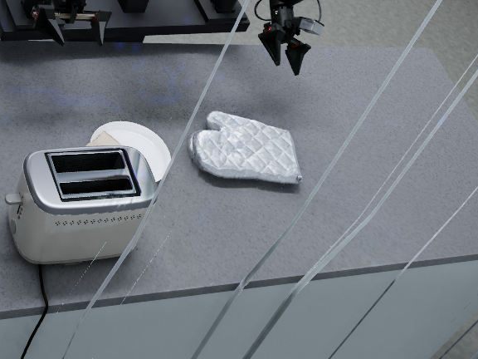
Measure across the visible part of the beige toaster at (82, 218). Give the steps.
Actual size ≈ 23.1 cm
Opposite edges: (78, 146), (85, 260)
Size in pixels = √((85 − 78)² + (260 − 146)²) = 114 px
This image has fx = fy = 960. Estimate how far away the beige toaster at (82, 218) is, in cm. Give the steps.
Depth = focal length × actual size ÷ size in pixels = 960 × 23.1 ÷ 114 = 194.5 cm
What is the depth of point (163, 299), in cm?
204.2
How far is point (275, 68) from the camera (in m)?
2.582
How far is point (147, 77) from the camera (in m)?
2.375
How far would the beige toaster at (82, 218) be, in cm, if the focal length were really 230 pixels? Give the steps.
Depth = focal length × actual size ÷ size in pixels = 230 × 23.1 ÷ 114 = 46.6 cm
